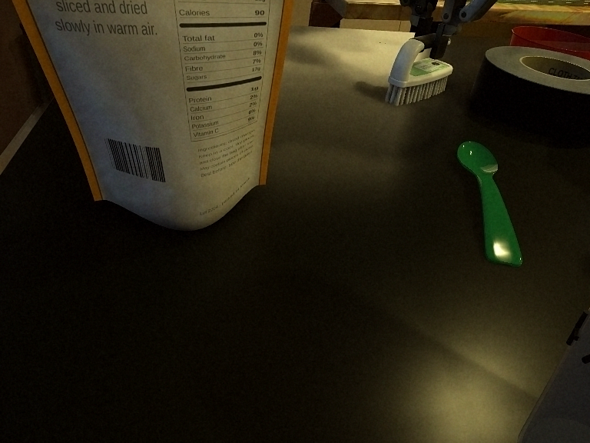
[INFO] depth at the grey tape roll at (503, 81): 448 mm
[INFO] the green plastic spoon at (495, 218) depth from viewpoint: 301 mm
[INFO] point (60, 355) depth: 197 mm
